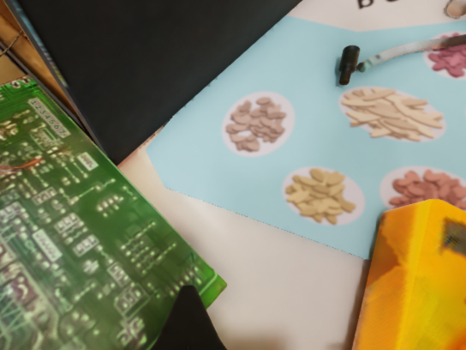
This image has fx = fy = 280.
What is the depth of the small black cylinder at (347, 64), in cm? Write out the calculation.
Physical size ≈ 2.3 cm
Edges: (342, 85), (352, 45)
Size in pixels = √((352 − 342)² + (85 − 45)²) = 41 px
Depth = focal length × physical size / size in pixels = 280 × 2.3 / 41 = 15.7 cm
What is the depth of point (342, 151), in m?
0.155
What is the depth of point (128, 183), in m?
0.133
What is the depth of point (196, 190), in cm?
14.7
